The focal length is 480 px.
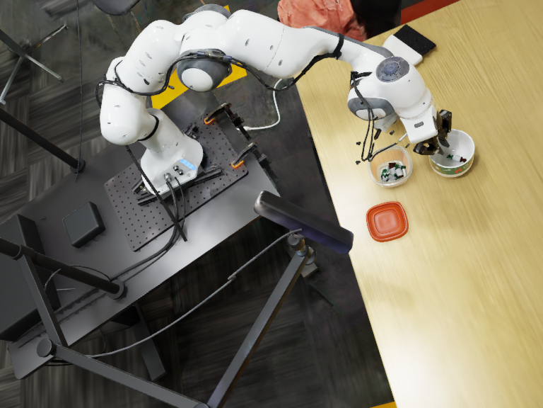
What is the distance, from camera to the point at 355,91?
1.102 m

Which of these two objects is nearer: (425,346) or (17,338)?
(425,346)

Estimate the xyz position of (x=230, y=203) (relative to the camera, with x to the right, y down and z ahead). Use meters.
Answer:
(-0.128, -0.001, 1.517)

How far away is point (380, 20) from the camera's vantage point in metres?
1.880

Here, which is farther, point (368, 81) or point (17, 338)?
point (17, 338)

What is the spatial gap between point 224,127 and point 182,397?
0.981m

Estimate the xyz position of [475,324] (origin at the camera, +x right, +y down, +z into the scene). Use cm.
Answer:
(51.0, 30.0, 120.4)

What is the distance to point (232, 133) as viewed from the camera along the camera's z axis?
5.308 feet

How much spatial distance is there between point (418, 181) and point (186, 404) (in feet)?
2.937

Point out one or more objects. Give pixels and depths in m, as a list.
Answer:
- chair [125,6]: 2.543 m
- red lid [391,216]: 1.378 m

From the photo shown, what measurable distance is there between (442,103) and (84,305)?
1.284 metres

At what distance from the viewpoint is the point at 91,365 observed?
954 millimetres

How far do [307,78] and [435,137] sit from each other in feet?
1.989

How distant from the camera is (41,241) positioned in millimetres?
1708

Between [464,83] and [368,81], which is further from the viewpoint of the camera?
[464,83]

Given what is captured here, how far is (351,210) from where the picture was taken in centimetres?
143.2

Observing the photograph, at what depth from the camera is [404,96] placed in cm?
105.2

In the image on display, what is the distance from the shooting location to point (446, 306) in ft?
4.077
